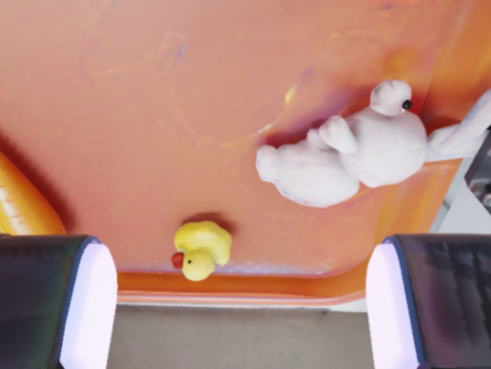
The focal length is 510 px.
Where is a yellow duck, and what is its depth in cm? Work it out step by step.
Location: (200, 255)
Edge pixels: (196, 280), (206, 221)
Apparent span = √((206 - 196)² + (280 - 221)²) = 60 px
Actual span ≈ 3.1 cm
Distance from the camera = focal length × actual span / apparent span = 510 × 3.1 / 60 = 26.4 cm
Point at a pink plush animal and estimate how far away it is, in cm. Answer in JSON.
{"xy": [347, 159], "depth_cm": 21.4}
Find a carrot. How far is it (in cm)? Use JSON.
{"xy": [16, 209], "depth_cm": 24.4}
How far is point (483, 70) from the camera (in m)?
0.194
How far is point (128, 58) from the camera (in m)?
0.208
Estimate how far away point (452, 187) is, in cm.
27.7
